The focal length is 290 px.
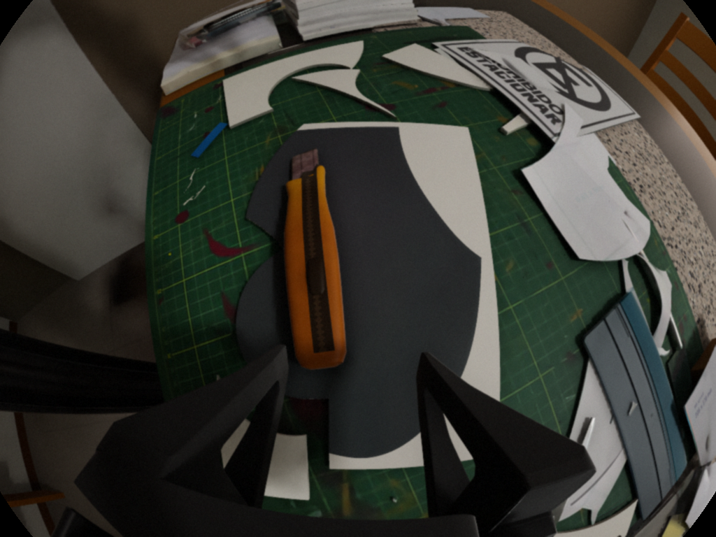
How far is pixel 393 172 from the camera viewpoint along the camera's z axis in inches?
7.78

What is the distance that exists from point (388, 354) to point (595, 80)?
0.481 metres

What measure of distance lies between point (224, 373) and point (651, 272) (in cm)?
33.4

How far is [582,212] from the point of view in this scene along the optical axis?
0.180m

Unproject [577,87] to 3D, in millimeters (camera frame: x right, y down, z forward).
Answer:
(282, -231, 245)

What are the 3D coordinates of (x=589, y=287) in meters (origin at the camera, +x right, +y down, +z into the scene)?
(0.168, 0.013, 0.164)

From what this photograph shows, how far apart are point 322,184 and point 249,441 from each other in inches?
6.10

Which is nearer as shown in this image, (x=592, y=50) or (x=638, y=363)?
(x=638, y=363)

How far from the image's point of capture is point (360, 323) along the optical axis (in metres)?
0.162

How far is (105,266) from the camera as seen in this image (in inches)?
40.83

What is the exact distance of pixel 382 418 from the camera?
143mm

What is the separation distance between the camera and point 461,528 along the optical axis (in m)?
0.028

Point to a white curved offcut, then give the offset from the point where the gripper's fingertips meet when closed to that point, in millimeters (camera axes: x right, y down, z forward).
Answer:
[411,60], offset (59, -261, 140)

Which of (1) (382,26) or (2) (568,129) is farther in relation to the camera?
(1) (382,26)

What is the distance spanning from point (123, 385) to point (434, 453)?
520 millimetres

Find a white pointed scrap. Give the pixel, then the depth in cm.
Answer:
(338, 82), 24.1 cm

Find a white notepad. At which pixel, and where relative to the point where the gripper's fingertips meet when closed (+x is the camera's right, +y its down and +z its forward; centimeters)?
(340, 14), offset (-2.0, -36.9, 16.4)

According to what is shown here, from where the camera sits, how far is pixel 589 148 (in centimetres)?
20.3

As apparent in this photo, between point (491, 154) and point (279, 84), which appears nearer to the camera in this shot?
point (491, 154)

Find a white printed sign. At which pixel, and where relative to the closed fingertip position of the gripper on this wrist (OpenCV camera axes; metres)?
(577,82), offset (0.292, -0.283, 0.138)

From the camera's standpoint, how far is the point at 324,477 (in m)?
0.136
